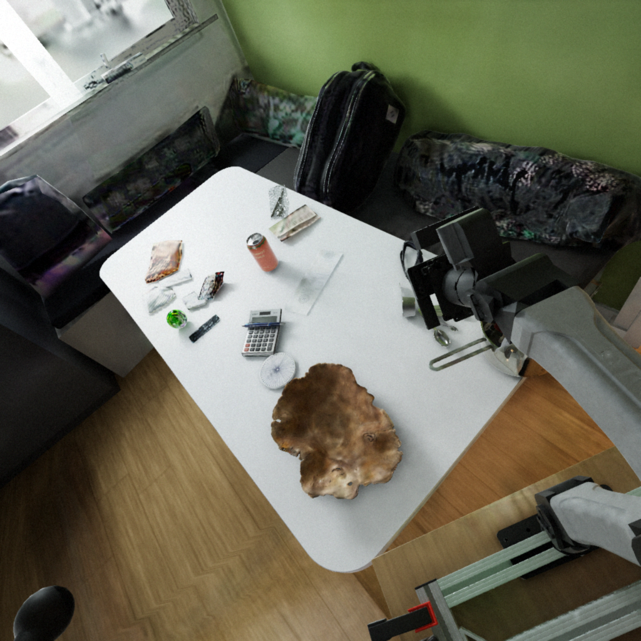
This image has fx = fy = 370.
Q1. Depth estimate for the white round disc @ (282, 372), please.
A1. 96.3 centimeters.

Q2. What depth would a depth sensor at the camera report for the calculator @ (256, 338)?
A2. 104.4 centimeters.

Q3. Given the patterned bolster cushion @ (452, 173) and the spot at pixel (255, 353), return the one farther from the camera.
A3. The patterned bolster cushion @ (452, 173).

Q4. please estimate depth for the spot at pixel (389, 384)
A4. 86.2 centimeters.

